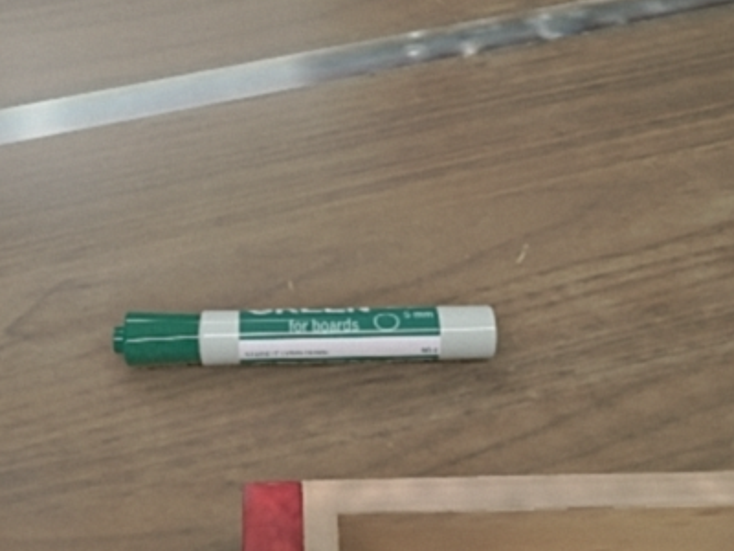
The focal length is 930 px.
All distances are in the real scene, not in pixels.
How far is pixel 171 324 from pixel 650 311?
6.39 inches

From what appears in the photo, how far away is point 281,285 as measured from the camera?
1.057 ft

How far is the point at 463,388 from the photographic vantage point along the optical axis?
1.008 feet

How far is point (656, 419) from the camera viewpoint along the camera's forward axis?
12.08 inches

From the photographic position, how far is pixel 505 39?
39.0 centimetres

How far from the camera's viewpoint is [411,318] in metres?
0.299

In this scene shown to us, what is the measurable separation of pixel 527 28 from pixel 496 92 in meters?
0.040

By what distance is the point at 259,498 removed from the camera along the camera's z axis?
0.146 metres

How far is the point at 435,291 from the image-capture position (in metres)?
0.325

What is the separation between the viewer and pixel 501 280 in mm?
330

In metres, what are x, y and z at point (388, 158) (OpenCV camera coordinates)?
(0.008, -0.044, 0.354)

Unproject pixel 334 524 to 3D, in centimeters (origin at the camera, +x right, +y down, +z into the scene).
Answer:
(-0.5, 3.8, 14.5)

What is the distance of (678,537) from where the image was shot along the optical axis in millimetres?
164

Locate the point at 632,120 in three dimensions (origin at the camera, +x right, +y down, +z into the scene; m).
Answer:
(0.103, -0.061, 0.371)
